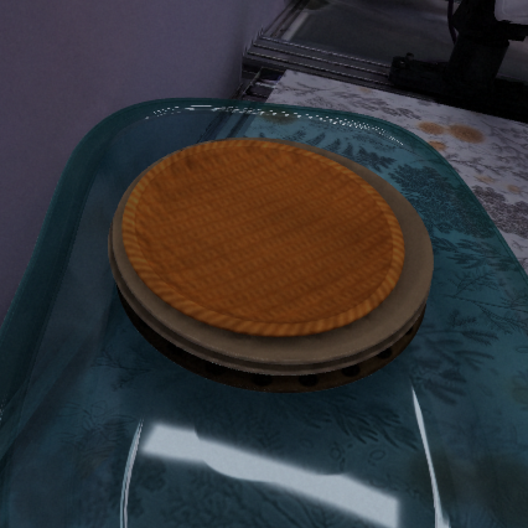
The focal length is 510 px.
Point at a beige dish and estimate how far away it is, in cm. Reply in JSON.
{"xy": [415, 267], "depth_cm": 31.4}
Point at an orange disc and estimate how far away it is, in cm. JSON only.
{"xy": [338, 244], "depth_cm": 32.7}
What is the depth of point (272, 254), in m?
0.311
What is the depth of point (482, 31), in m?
0.600
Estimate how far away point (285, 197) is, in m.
0.354
